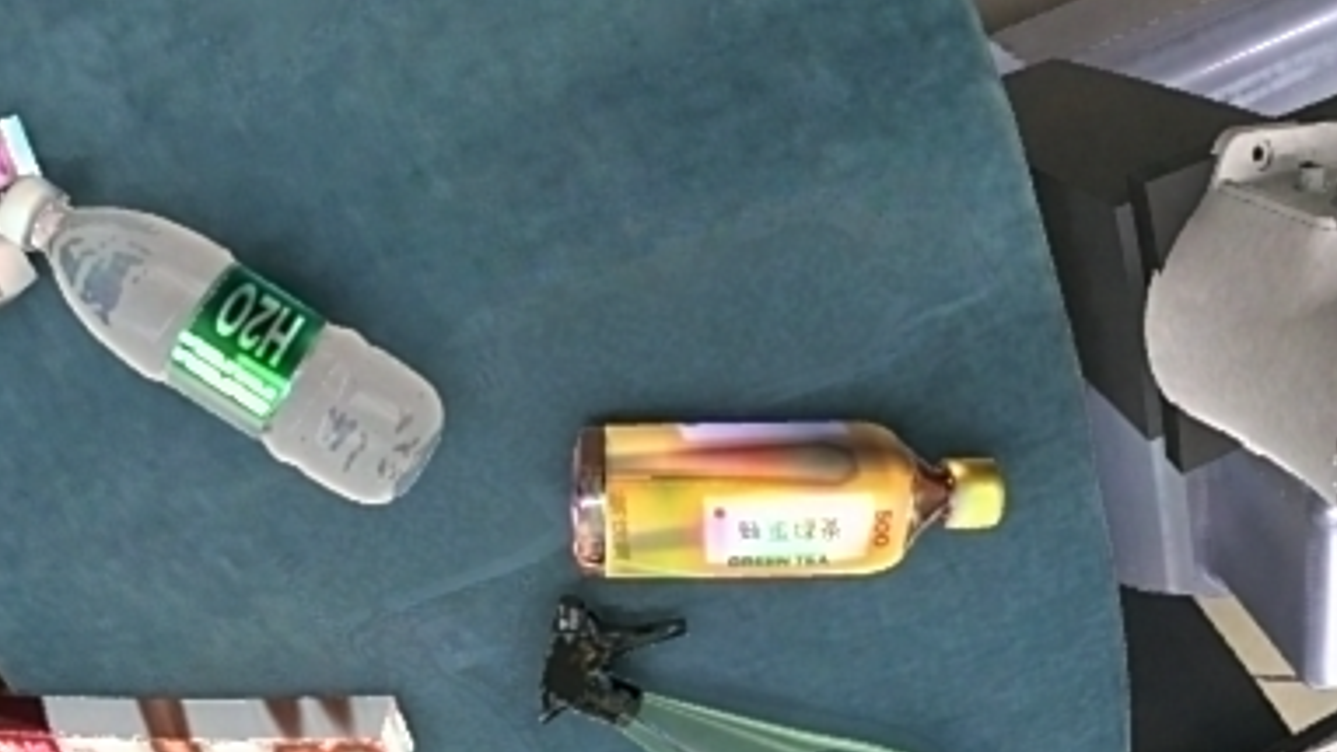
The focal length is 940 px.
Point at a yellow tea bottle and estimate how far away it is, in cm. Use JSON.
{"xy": [747, 508], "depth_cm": 40.0}
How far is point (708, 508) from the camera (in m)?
0.40
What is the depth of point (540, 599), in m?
0.50
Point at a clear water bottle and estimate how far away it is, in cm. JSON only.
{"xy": [208, 313], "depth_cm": 37.5}
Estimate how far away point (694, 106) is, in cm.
38.6
